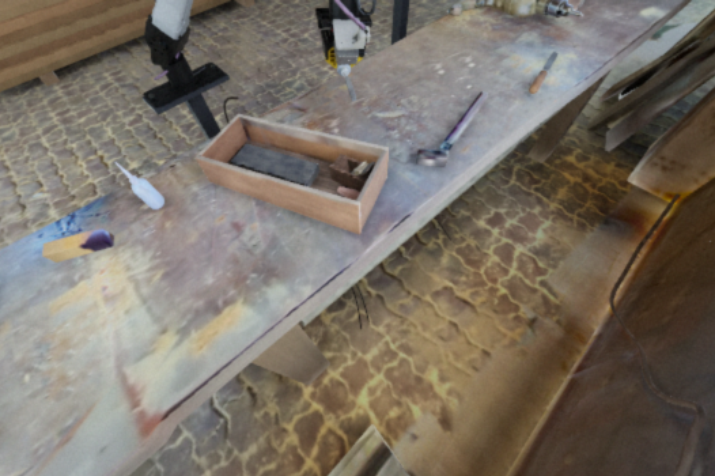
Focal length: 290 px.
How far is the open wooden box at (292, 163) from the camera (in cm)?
57.3
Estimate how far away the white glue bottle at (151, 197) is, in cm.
51.8
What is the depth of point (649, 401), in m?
0.623
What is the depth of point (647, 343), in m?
0.770
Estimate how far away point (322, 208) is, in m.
0.500
